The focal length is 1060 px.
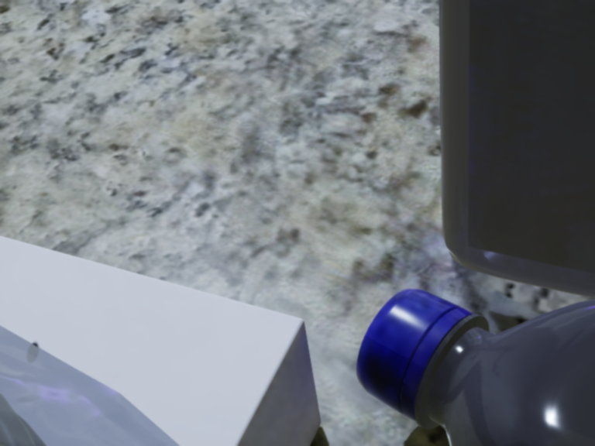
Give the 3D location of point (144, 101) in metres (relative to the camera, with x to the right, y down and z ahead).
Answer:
(-0.058, -0.046, 0.401)

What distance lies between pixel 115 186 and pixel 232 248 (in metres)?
0.06

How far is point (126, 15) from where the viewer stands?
0.44m

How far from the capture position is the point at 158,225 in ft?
1.16

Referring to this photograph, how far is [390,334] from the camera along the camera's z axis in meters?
0.26

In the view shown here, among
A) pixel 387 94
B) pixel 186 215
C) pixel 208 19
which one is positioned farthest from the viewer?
pixel 208 19

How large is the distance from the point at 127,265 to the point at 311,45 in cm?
12.6

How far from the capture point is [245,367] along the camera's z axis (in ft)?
0.82

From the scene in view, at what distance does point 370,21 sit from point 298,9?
32mm

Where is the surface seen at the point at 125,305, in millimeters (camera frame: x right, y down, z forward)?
(-44, 21, 268)

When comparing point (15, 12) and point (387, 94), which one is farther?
point (15, 12)

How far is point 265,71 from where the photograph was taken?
15.97 inches

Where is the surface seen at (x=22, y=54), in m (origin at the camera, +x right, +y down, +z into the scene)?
(-0.112, -0.069, 0.431)

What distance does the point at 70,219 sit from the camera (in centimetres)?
36.0

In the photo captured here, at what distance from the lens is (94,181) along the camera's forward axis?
0.37 meters

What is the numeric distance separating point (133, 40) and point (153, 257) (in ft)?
0.40

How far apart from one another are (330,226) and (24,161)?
0.12 meters

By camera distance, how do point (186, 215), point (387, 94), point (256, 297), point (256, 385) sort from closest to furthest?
point (256, 385) → point (256, 297) → point (186, 215) → point (387, 94)

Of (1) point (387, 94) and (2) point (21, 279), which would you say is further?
(1) point (387, 94)

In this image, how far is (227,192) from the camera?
361 mm

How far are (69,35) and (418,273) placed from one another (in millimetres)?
196

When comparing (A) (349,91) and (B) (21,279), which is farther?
(A) (349,91)

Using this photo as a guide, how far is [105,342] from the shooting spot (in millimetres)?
260
